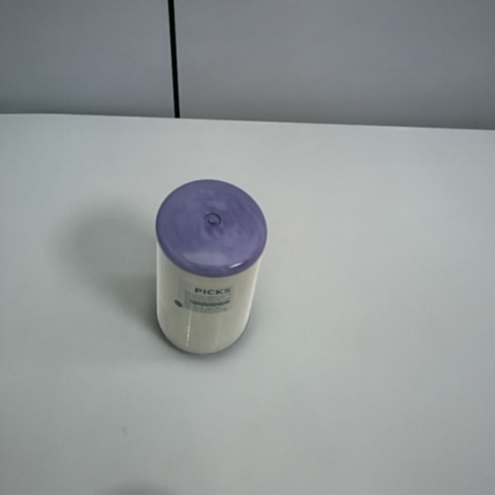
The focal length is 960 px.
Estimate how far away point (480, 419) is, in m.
0.620
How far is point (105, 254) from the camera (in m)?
0.671
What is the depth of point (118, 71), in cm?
69.1
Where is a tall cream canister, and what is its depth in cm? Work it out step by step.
Location: (218, 306)
Edges: (157, 295), (250, 307)
Size in pixels = sqrt((250 - 157)^2 + (307 - 295)^2) = 94 px
Real size ≈ 5.9 cm
Distance from the camera = focal length * real size / size in pixels = 960 * 5.9 / 94 = 60.3 cm
